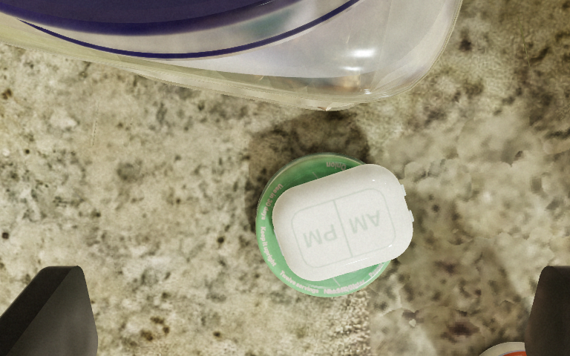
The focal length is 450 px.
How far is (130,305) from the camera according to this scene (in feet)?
0.82

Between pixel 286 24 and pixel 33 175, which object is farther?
pixel 33 175

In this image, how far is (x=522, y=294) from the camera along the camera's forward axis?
0.24 meters

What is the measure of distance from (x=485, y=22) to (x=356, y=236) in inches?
4.84

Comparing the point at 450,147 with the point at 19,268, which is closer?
the point at 450,147

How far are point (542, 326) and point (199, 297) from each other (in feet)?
0.62

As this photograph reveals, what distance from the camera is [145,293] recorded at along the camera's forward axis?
0.25 m

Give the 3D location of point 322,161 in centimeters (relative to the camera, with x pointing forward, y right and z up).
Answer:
(21.6, 1.8, 0.8)

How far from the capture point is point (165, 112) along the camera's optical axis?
0.23 metres

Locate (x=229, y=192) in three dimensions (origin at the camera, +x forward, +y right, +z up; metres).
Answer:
(0.238, -0.029, -0.008)

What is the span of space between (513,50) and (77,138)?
22.5 cm

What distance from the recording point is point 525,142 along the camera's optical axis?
0.23m

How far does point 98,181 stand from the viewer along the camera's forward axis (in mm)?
241

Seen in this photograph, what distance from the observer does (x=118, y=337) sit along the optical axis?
25.2 cm

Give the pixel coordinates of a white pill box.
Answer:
[335, 235]

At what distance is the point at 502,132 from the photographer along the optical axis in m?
0.23

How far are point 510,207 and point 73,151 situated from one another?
22.8cm

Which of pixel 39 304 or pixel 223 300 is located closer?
pixel 39 304
